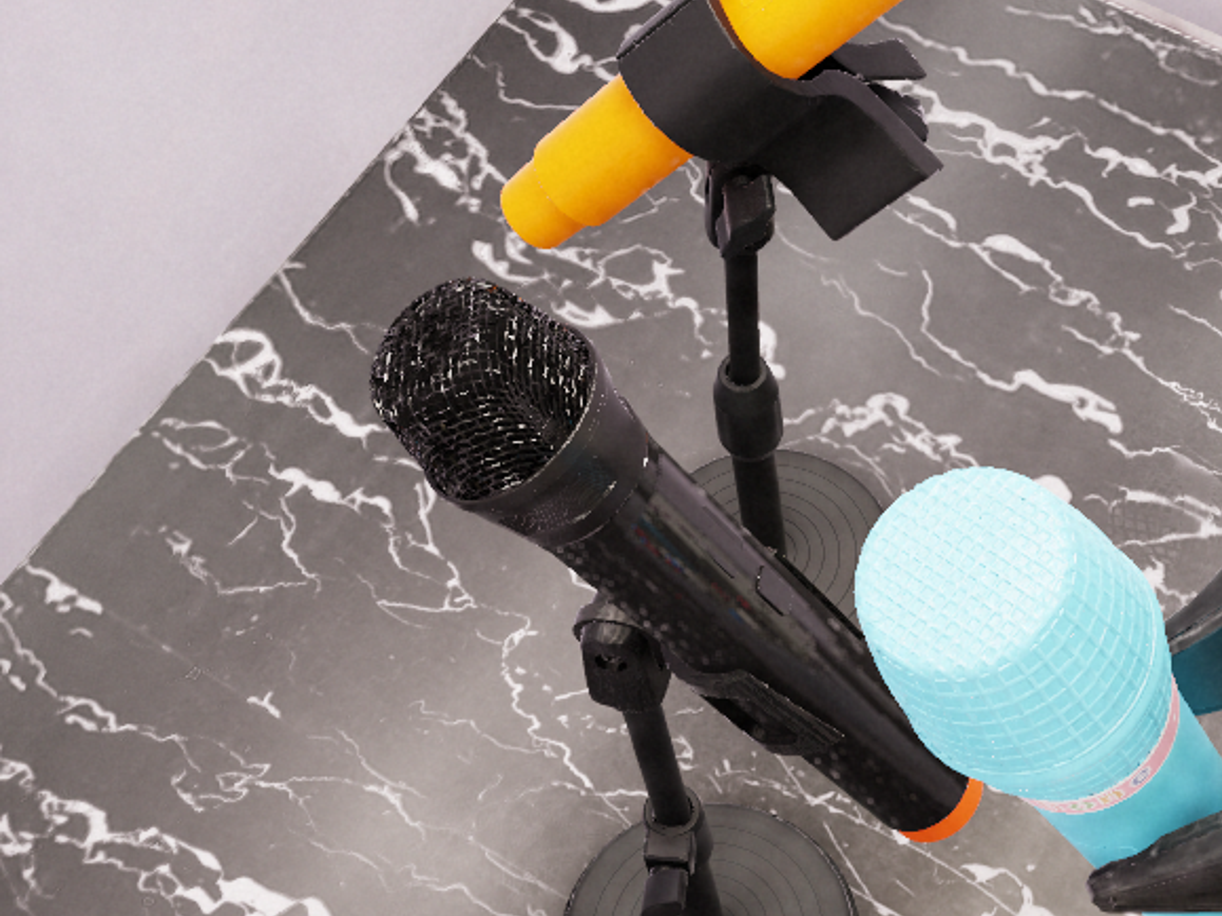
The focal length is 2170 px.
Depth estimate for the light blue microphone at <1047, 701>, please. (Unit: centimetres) Around 33.5 cm.
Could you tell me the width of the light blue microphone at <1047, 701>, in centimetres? That'd be about 4.5 cm.
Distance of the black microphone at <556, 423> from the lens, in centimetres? It's 48.3 cm away.
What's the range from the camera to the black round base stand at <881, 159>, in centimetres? About 65.0 cm.
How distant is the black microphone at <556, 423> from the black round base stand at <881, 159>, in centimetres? About 20.6 cm apart.
